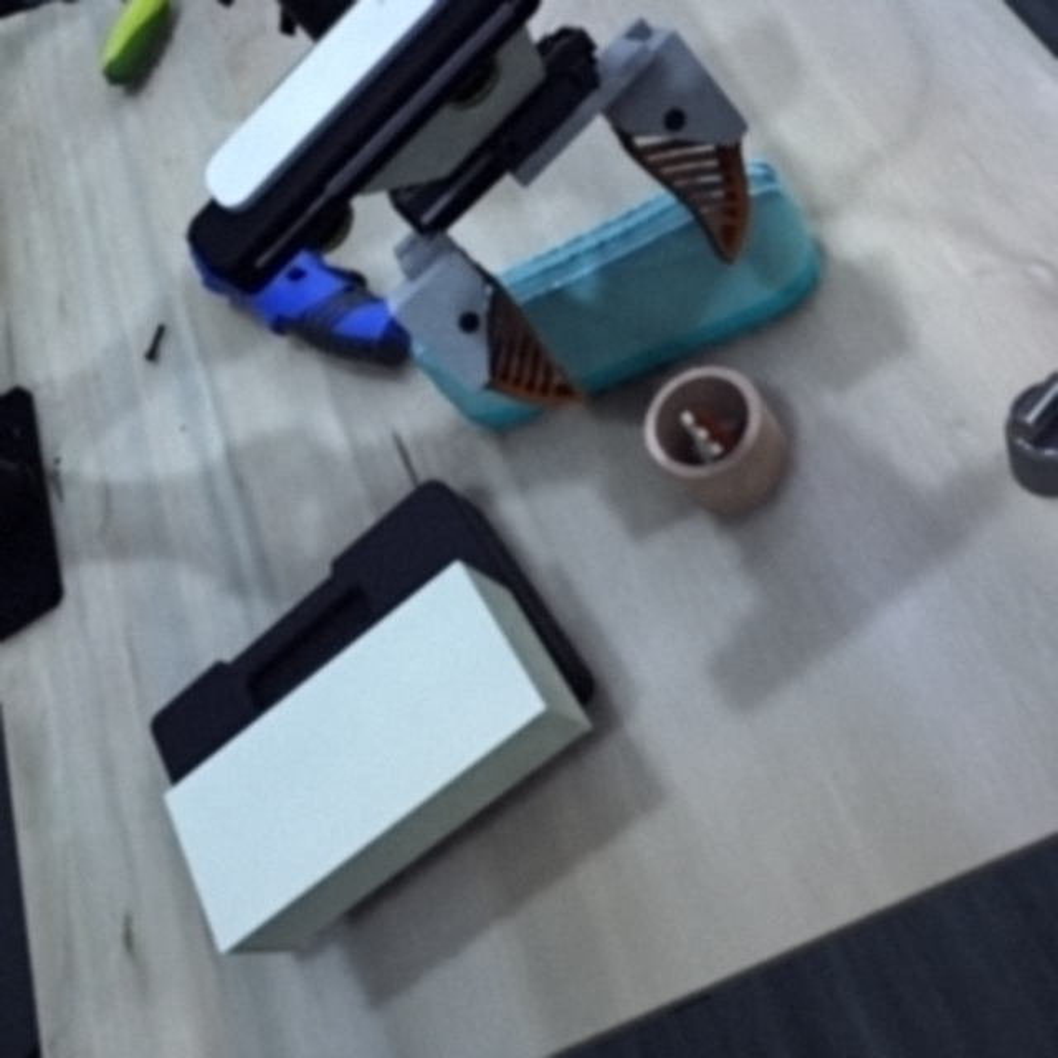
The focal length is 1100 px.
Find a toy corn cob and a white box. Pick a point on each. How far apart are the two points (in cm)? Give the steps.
Toy corn cob: at (136, 52), depth ≈ 90.4 cm
White box: at (354, 800), depth ≈ 49.0 cm
Gap across the image ≈ 57.1 cm
Depth gap = 90.4 - 49.0 = 41.4 cm
Total distance = sqrt(gap across the image^2 + depth gap^2) = sqrt(57.1^2 + 41.4^2) = 70.5 cm
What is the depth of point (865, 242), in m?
0.58
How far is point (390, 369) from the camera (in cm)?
70.0
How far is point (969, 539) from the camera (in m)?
0.51
